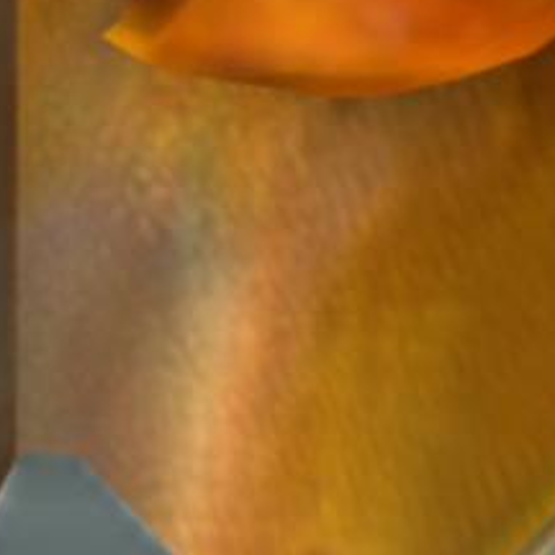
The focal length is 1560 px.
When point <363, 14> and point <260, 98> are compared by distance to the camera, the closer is point <363, 14>.
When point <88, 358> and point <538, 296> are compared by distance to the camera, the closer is point <538, 296>.
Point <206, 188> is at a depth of 18.3 centimetres.
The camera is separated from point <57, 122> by 18.9 centimetres.
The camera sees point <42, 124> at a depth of 18.9 centimetres.
